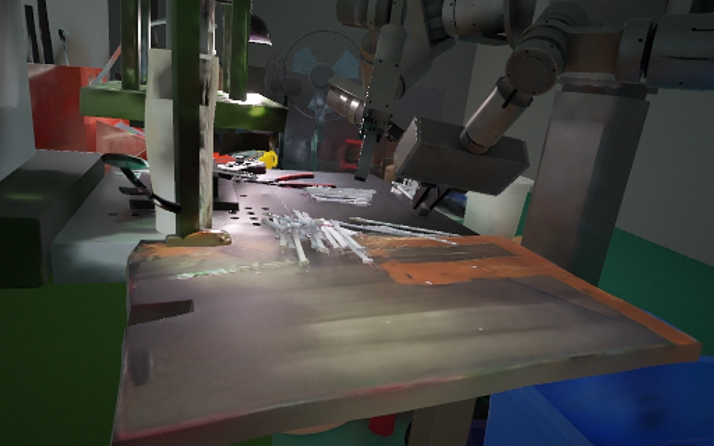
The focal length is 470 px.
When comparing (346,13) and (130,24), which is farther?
(346,13)

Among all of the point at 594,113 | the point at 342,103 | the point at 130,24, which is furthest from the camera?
the point at 342,103

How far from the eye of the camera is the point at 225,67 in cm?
74.0

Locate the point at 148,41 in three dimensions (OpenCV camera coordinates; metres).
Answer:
(-0.310, -0.271, 0.692)

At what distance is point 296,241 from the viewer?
0.515 meters

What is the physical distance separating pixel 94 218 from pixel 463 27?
1023 mm

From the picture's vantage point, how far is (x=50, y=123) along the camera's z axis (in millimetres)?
831

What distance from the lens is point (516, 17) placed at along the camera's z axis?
1.125 m

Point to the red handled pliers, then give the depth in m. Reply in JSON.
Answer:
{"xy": [300, 176], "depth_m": 0.918}

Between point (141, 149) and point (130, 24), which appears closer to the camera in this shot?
point (130, 24)

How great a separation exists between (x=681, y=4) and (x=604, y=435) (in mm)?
745

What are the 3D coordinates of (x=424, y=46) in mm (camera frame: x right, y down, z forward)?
(188, -491, 1296)

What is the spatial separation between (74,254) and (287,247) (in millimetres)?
222

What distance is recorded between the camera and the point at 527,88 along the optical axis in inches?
20.20

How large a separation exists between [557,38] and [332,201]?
414mm

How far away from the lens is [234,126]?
58.3cm

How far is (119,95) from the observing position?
0.531 m

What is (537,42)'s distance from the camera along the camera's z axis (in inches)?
19.16
